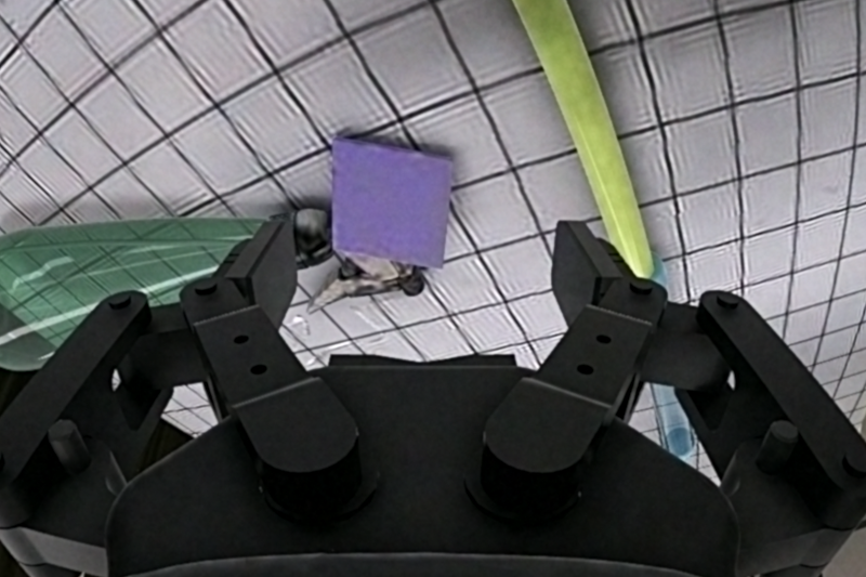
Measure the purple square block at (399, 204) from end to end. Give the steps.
True size ≈ 5.6 cm
Endpoints: (332, 193), (447, 213)
Size in the image = √((447 - 332)² + (213 - 193)²) = 117 px
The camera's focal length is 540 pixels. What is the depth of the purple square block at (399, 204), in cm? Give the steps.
Depth = focal length · true size / size in the image = 540 · 5.6 / 117 = 25.8 cm
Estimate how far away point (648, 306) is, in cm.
9.8
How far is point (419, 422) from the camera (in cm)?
7.2
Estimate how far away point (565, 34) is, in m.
0.185
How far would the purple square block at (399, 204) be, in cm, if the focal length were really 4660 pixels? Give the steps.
Depth = focal length · true size / size in the image = 4660 · 5.6 / 117 = 223.0 cm
